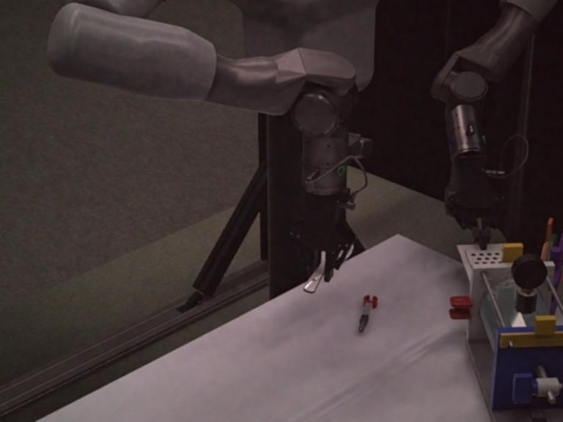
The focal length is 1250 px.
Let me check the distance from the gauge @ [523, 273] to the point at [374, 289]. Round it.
0.3 m
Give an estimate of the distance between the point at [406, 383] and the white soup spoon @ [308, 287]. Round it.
0.2 m
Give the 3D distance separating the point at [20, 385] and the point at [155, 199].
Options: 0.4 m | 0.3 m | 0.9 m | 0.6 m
0.9 m
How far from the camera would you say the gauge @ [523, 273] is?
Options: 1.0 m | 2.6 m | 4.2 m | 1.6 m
1.6 m
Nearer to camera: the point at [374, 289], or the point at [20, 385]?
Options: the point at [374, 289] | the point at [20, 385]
the point at [374, 289]
